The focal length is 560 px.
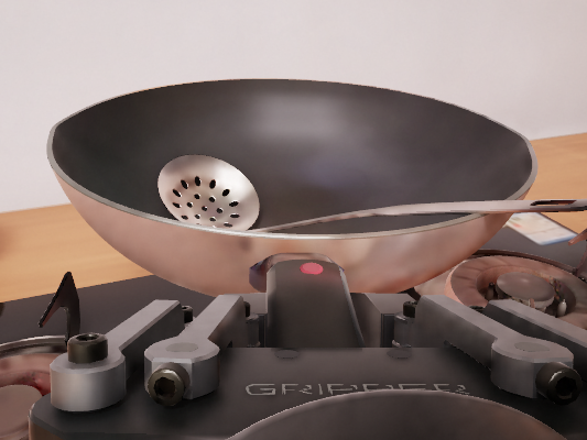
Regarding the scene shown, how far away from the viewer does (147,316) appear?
0.328ft

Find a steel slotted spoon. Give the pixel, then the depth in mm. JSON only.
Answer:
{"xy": [224, 178], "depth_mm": 420}

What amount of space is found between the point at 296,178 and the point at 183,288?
152 millimetres

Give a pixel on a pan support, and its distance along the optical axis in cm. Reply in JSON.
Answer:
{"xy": [66, 296], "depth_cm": 40.8}

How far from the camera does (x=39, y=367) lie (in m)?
0.376

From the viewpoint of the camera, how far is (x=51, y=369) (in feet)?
0.245

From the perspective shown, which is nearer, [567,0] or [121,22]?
[121,22]

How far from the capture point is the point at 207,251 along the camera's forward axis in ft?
0.757

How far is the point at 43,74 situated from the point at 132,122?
0.277m

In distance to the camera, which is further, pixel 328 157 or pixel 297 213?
pixel 328 157

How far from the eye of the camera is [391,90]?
450mm

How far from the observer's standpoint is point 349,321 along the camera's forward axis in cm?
16.4

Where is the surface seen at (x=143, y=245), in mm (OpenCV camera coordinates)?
(-66, 11, 246)

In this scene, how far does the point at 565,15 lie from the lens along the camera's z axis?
2.802 feet

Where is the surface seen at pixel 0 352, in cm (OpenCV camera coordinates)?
(-22.0, 10.0, 41.3)

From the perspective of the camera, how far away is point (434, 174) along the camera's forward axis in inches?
16.22

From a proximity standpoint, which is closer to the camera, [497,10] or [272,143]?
[272,143]

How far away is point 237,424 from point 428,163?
37.1 cm

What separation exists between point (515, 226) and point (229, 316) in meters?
0.592
